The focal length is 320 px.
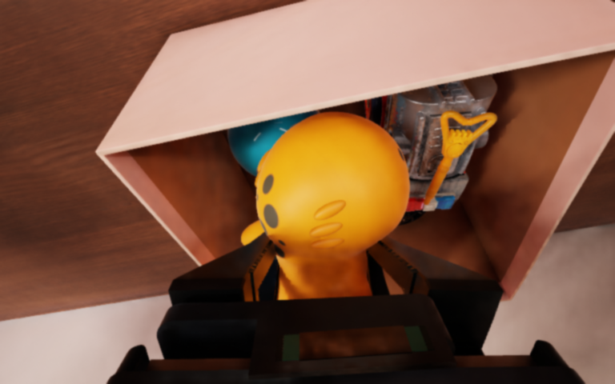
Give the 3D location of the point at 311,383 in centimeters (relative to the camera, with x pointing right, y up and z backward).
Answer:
(0.1, -3.9, -6.5)

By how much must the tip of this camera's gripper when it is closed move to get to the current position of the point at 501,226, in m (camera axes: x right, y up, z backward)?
(0.123, 0.000, -0.048)

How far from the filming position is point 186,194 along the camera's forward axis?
170 millimetres

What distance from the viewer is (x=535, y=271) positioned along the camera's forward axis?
0.326 m

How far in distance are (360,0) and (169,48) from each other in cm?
10.0

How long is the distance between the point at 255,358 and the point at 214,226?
13.6 centimetres

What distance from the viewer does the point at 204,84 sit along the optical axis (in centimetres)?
13.0

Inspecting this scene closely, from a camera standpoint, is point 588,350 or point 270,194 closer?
point 270,194

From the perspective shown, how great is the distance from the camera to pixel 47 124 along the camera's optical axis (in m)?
0.226

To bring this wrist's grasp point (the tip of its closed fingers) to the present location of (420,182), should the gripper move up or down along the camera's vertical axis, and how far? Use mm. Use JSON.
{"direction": "up", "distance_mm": 29}

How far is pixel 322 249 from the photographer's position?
0.120m

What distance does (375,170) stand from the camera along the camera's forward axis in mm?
114

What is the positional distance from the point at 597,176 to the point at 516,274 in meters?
0.158

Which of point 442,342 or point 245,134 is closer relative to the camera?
point 442,342

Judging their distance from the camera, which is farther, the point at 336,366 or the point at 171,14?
the point at 171,14

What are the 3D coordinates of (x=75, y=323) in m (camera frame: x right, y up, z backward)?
(-0.315, -0.179, -0.437)

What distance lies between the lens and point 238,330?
0.261 feet

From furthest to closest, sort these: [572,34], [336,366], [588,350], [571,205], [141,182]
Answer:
1. [571,205]
2. [588,350]
3. [141,182]
4. [572,34]
5. [336,366]

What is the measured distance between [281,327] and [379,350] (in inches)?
0.89

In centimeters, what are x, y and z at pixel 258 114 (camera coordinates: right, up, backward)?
(-1.6, 2.6, -10.6)

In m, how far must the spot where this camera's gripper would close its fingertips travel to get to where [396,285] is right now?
0.111

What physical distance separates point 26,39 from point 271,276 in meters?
0.195

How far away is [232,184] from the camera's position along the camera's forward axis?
0.775 ft

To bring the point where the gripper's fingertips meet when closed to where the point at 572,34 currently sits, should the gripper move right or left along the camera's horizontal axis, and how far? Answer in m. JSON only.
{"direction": "right", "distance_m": 0.074}

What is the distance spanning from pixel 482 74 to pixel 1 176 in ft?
1.131

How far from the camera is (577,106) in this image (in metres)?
0.129

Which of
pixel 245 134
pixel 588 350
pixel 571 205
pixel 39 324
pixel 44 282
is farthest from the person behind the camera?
pixel 39 324
